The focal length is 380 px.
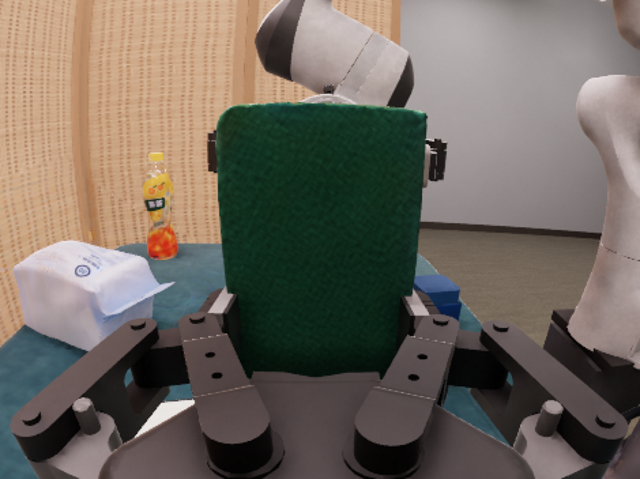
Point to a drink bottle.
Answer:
(160,214)

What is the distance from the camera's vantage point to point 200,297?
59.0cm

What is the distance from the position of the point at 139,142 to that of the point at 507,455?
1.13 m

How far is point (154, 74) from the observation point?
938 mm

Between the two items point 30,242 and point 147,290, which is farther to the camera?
point 30,242

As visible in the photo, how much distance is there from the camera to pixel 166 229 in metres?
0.74

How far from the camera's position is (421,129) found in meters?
0.12

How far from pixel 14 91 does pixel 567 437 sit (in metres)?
1.07

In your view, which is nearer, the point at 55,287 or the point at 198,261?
the point at 55,287

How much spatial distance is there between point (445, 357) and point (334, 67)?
0.34 m

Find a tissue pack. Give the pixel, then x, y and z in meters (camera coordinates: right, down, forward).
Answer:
(97, 279), at (-0.267, 0.044, 0.399)

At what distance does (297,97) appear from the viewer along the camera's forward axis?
1.05 metres

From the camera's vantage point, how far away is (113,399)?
0.08 meters

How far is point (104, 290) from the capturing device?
395 mm

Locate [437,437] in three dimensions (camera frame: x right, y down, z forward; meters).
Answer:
(0.022, 0.038, 0.063)

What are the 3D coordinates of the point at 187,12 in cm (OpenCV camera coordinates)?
(-38.6, -64.0, 90.3)

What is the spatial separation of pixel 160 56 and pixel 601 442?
45.48 inches

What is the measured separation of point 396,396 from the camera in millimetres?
65

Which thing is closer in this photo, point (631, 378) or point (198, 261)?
point (631, 378)
